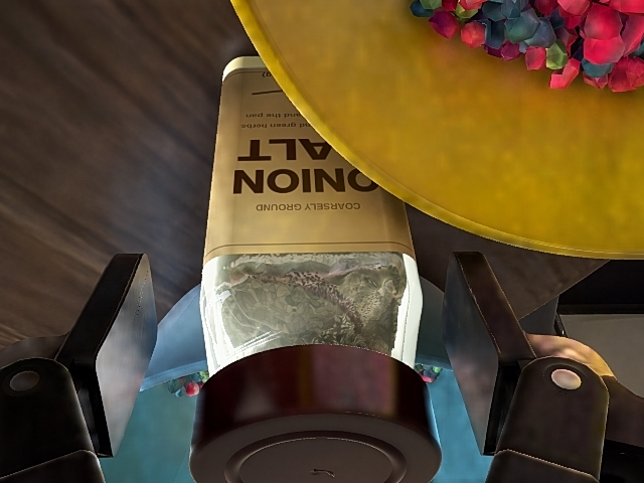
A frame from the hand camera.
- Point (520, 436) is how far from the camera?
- 8.1 cm.
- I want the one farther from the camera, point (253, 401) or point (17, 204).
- Point (17, 204).
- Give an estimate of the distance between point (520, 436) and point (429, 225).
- 14.3 cm.
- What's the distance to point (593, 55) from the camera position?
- 13.2 cm.
